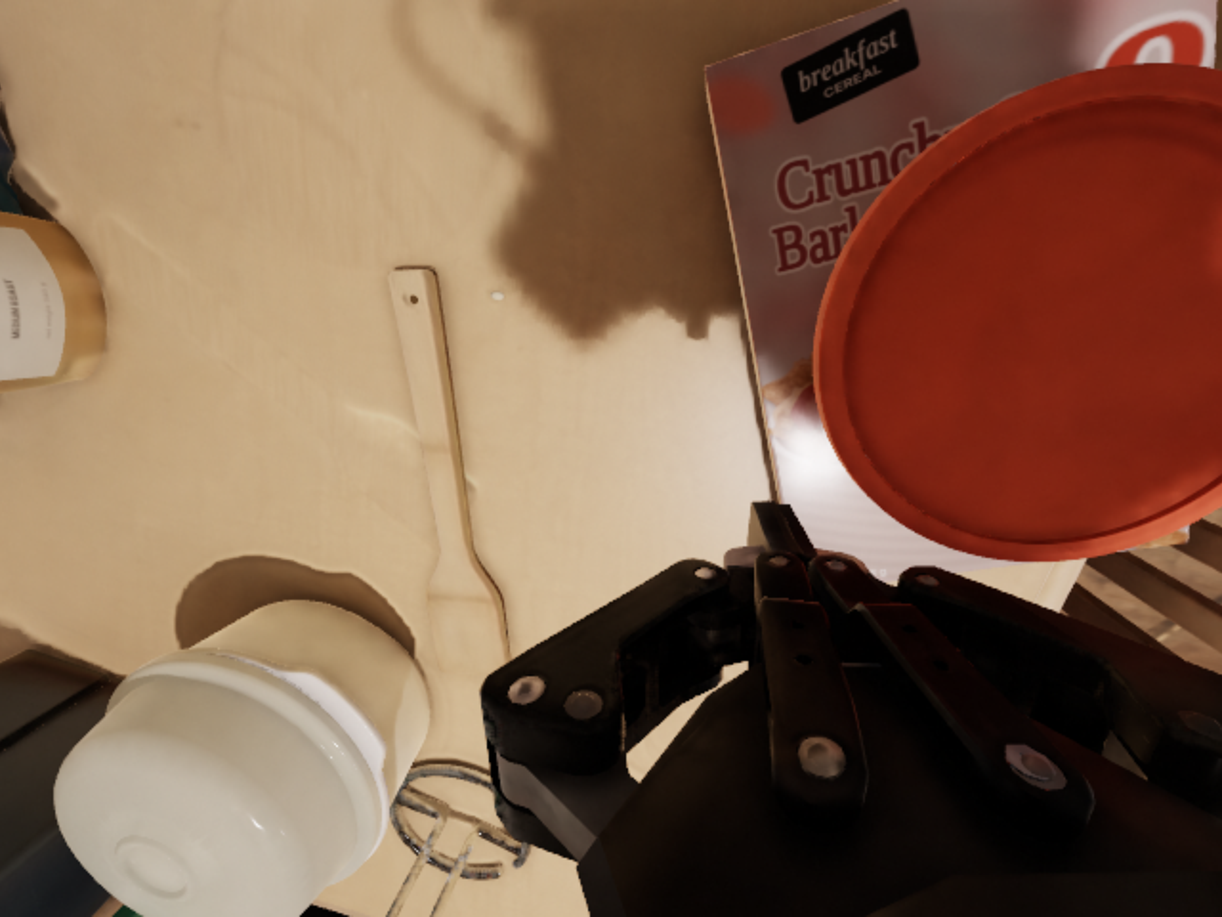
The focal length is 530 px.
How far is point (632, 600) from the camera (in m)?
0.108
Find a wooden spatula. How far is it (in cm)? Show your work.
Pixel: (472, 595)
Opposite edges: (401, 271), (479, 675)
Apparent size = √((479 − 401)² + (675 − 271)²) = 411 px
Actual size ≈ 29.7 cm
Depth = focal length × actual size ÷ apparent size = 530 × 29.7 ÷ 411 = 38.3 cm
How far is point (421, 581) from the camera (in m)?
0.401
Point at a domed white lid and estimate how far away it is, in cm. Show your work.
Pixel: (270, 791)
Opposite edges: (104, 718), (331, 884)
Apparent size = √((331 − 104)² + (884 − 718)²) = 281 px
Actual size ≈ 16.9 cm
Depth = focal length × actual size ÷ apparent size = 530 × 16.9 ÷ 281 = 31.9 cm
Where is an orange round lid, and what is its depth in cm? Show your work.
Pixel: (1169, 253)
Opposite edges: (992, 107), (1198, 519)
Apparent size = √((1198 − 992)² + (519 − 107)²) = 461 px
Actual size ≈ 15.5 cm
Depth = focal length × actual size ÷ apparent size = 530 × 15.5 ÷ 461 = 17.8 cm
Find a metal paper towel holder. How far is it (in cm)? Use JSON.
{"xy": [468, 872], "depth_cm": 48.8}
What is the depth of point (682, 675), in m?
0.120
